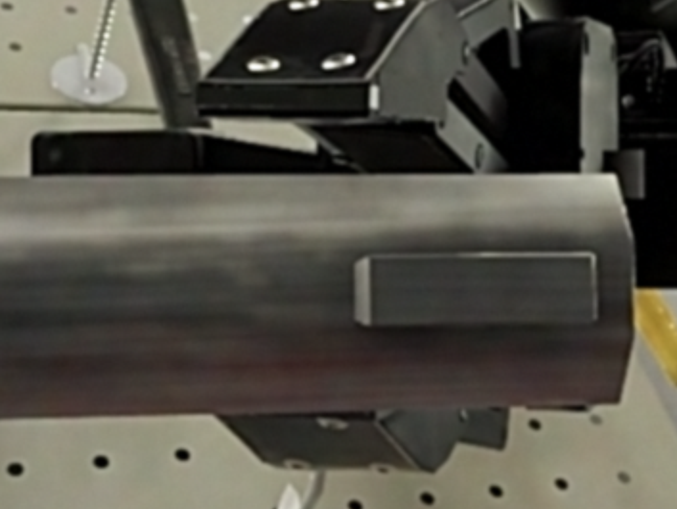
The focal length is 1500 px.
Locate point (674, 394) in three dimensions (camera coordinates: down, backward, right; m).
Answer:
(0.066, -0.697, 0.157)

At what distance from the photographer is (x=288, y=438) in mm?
234

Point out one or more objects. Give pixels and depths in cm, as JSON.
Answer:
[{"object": "metallic cylinder", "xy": [79, 319], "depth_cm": 14.6}]

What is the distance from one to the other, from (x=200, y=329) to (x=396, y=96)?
0.261ft

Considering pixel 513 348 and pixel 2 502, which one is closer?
pixel 513 348

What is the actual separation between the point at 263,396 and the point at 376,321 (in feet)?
0.086

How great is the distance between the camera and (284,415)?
0.217 meters

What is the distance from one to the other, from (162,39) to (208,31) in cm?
16.3

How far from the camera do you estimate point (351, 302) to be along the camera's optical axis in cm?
14.7

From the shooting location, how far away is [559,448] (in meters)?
0.599

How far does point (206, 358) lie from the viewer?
0.485 ft

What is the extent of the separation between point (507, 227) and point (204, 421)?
42.2cm

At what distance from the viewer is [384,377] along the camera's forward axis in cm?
15.1

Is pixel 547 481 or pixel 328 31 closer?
pixel 328 31

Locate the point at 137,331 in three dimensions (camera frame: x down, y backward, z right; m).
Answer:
(0.007, -0.146, -0.019)

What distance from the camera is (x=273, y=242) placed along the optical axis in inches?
5.79

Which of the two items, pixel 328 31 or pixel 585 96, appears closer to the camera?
pixel 328 31

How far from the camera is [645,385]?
2.092 ft
